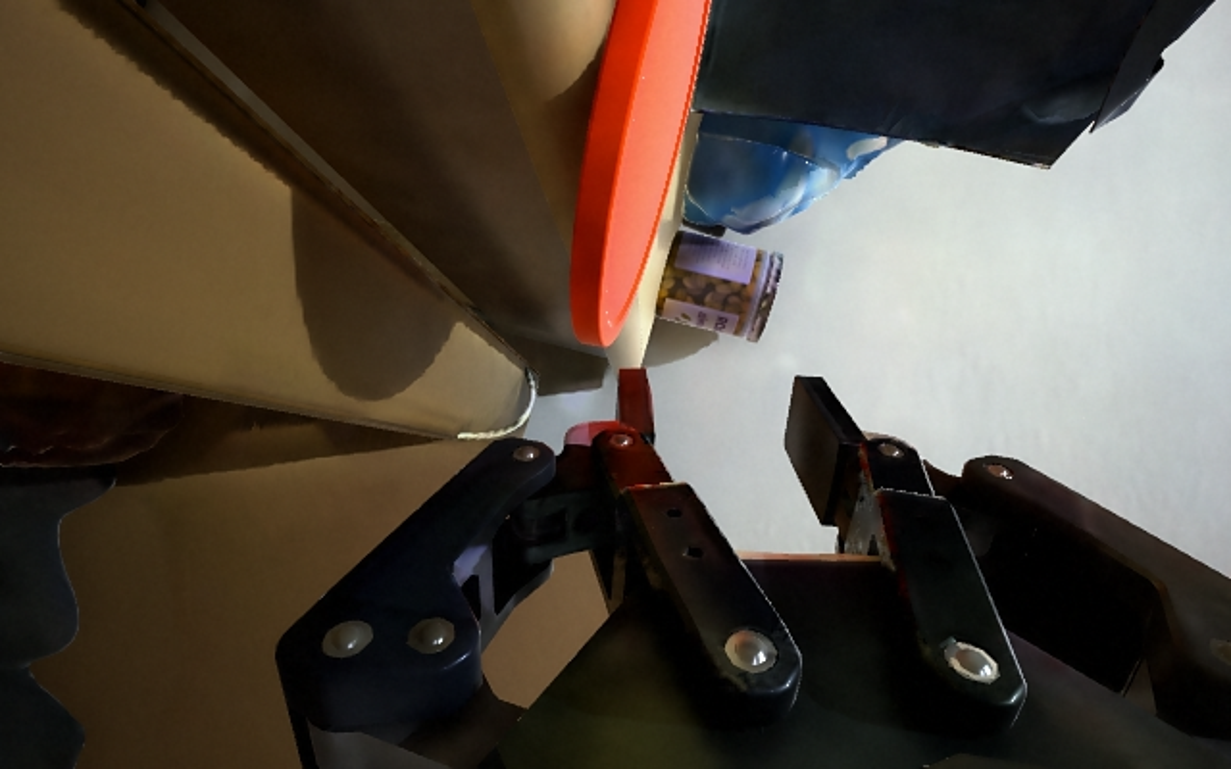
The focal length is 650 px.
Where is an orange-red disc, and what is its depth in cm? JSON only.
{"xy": [633, 148], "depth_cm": 18.2}
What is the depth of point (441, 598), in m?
0.085
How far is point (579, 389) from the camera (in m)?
0.667
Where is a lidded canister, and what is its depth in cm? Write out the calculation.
Position in the image: (718, 273)
Edges: (707, 330), (729, 242)
Apparent size = sqrt((729 - 707)^2 + (330 - 242)^2) = 91 px
Physical size ≈ 8.2 cm
Distance = focal length * physical size / apparent size = 650 * 8.2 / 91 = 58.6 cm
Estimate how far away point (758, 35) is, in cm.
36.6
